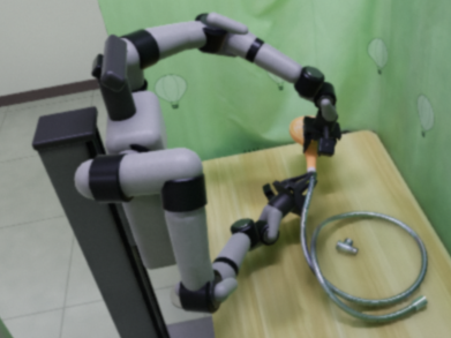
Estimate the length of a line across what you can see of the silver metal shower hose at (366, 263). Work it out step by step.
Actual size ~ 30.6 cm
Opposite edges: (300, 231), (417, 288)
Size in the image = sqrt((417 - 300)**2 + (288 - 231)**2) = 130 px
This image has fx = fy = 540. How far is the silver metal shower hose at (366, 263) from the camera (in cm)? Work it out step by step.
Depth = focal length * actual size / size in the image = 540 * 30.6 / 130 = 127.1 cm
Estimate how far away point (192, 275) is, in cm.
105.2
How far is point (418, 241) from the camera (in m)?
1.40
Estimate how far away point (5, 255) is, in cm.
262.8
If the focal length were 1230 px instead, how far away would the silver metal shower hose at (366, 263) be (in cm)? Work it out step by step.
Depth = focal length * actual size / size in the image = 1230 * 30.6 / 130 = 289.5 cm
